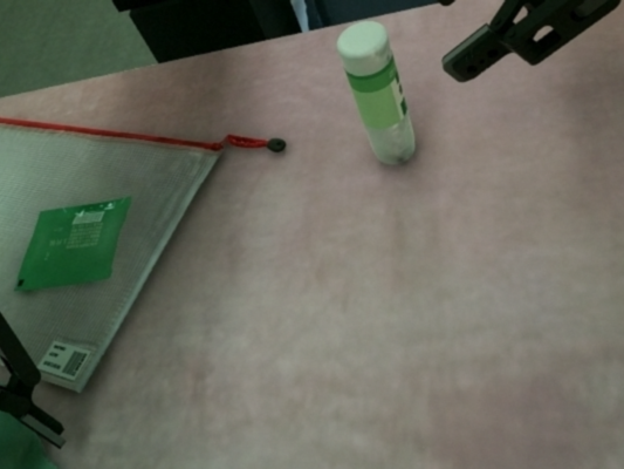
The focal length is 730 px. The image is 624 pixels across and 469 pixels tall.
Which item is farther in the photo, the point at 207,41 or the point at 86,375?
the point at 207,41

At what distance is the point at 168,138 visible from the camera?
0.67m

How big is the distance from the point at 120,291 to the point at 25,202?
0.17 m

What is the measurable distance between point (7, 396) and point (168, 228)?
19.1cm

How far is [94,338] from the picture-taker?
1.835 ft

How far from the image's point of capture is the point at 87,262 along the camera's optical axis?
23.81 inches

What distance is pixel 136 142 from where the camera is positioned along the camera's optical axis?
0.68 m

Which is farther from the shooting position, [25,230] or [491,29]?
[25,230]

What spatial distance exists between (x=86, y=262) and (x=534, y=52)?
0.39 m

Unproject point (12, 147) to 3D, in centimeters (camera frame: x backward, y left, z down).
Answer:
(-73.6, 30.3, -8.8)

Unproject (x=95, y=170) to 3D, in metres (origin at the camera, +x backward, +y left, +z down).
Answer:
(-0.677, 0.201, -0.059)

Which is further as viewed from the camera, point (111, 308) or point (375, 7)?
point (375, 7)

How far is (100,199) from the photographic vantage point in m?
0.65

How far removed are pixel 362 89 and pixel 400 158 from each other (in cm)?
7.8

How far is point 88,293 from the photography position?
592 millimetres

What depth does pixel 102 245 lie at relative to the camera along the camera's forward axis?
2.005ft

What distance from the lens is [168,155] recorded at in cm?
65.4

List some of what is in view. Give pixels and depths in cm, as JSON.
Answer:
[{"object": "mesh pouch", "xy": [56, 324], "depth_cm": 58.3}, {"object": "white green cylinder", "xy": [390, 127], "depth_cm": 53.8}, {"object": "green flat packet", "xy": [84, 246], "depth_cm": 61.4}]
